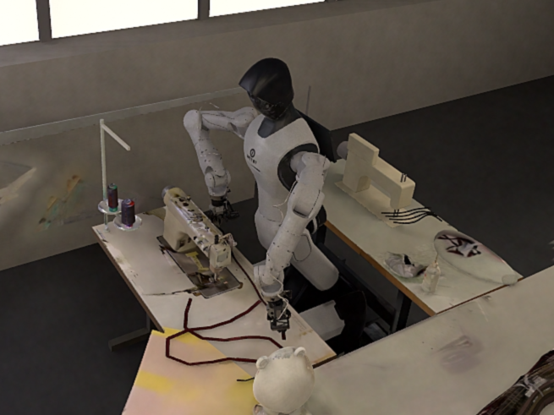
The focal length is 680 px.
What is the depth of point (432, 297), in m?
2.956
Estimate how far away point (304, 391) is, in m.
2.268
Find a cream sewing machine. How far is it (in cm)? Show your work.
Location: (199, 261)
Opposite edges: (164, 198), (235, 286)
Span in the image = √((235 - 164)² + (286 - 198)²) = 113 px
Actual span ≈ 53.3 cm
Depth = focal length × actual span / span in the image = 680 × 53.3 / 113 = 320.7 cm
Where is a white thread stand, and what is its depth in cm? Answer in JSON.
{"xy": [106, 209], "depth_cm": 309.7}
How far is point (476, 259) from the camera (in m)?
3.139
